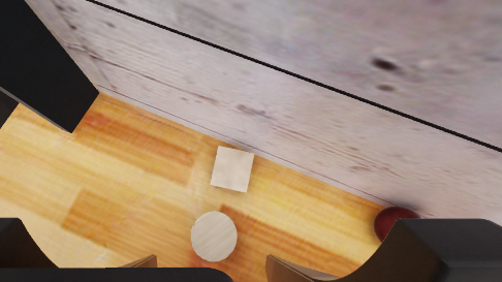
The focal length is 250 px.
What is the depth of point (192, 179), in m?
0.206
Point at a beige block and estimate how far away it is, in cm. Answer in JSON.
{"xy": [228, 171], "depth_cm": 19.6}
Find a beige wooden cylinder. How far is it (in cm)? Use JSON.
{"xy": [210, 242], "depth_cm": 16.3}
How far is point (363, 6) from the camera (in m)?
0.065
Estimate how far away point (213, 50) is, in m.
0.107
